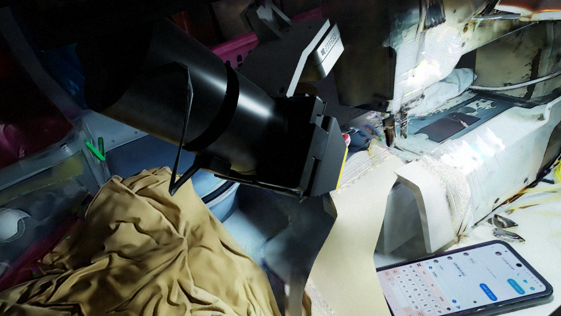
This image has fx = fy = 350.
Q: What distance separates the smartphone located at (427, 302) from the camera?
A: 364 mm
Q: Quick one: the spot at (169, 61) or the spot at (371, 88), which is farther out from the camera?
A: The spot at (371, 88)
Q: please estimate depth for the spot at (450, 287)
A: 376 mm
Q: Estimate the camera's range to the spot at (480, 244).
A: 416 mm
Q: distance from camera to the spot at (270, 118)?
A: 214 mm
Q: how far away is the spot at (329, 4) from the camera in this shot
A: 345 mm
Q: How far away from the viewer does the spot at (51, 103) sit?
A: 444 mm
